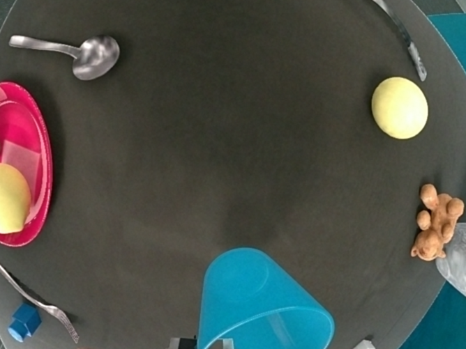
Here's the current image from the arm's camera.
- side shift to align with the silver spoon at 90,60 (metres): left 0.113
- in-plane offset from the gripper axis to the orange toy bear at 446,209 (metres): right 0.332, up 0.041
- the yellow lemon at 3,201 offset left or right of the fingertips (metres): left 0.179
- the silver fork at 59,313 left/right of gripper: left
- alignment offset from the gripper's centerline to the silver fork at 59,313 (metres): left 0.214, down 0.108
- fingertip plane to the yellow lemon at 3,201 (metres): 0.041
